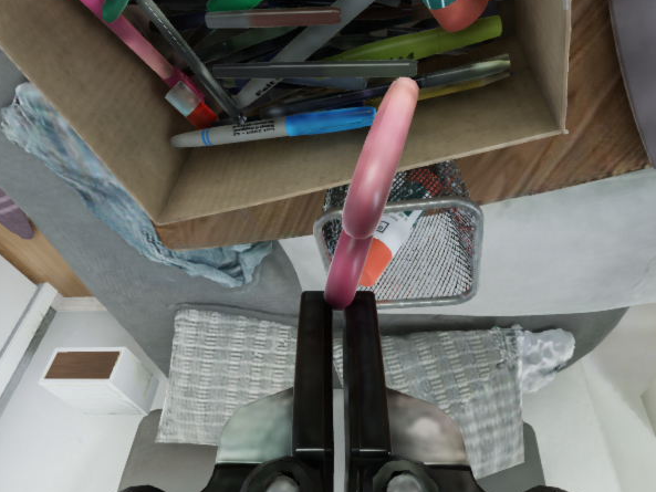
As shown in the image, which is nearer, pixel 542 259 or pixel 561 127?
pixel 561 127

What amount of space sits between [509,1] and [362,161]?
0.26 metres

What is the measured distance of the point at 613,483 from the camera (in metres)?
1.48

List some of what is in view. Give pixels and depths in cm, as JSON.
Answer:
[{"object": "pink scissors", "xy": [354, 243], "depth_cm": 9.0}, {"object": "blue white marker", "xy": [226, 135], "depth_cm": 28.8}, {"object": "long yellow pencil", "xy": [438, 91], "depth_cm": 25.3}, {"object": "dark pen", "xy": [288, 107], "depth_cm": 26.8}]

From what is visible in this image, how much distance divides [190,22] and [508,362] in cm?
118.0

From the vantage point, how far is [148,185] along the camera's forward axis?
0.926 feet

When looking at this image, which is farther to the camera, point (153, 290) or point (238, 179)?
point (153, 290)

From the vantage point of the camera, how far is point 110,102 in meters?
0.26

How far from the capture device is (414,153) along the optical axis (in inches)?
9.71

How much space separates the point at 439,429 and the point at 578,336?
63.35 inches

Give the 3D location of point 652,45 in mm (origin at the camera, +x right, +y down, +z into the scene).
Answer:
(192, -119, 274)

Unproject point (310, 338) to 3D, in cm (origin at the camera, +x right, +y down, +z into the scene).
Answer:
(-0.3, 1.8, 8.9)

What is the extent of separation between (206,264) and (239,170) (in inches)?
38.49

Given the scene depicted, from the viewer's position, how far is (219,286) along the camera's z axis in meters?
1.34

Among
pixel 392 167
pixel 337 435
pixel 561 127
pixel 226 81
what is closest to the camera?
pixel 392 167

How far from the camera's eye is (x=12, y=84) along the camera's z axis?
902 millimetres

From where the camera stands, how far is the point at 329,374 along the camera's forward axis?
83 mm

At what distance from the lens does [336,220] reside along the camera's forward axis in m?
0.33
